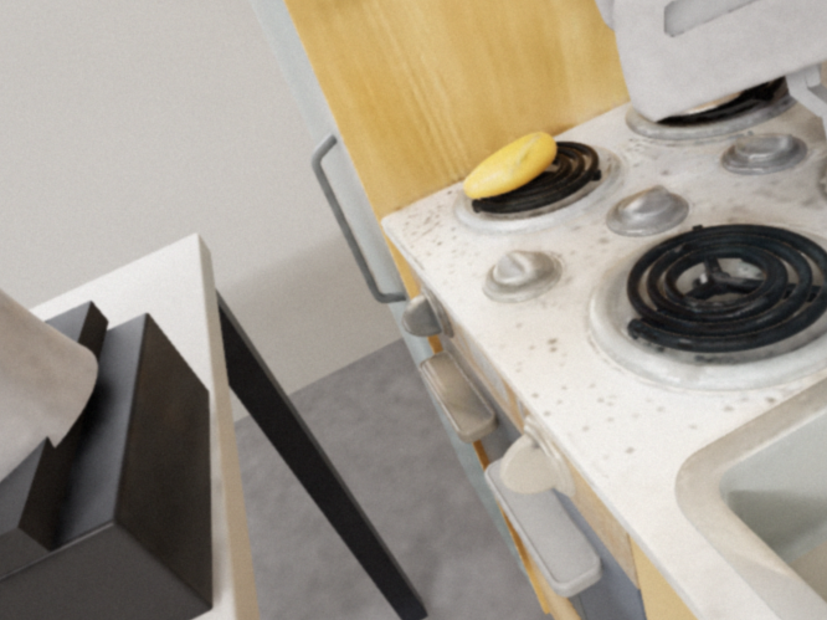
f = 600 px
### Quick one: is the yellow banana under 5 centimeters wide?
Yes

### What is the true length of the yellow banana, not its size in pixels?
Approx. 7.5 centimeters

### Please report the distance between the lens and the yellow banana.
Approx. 41.9 centimeters

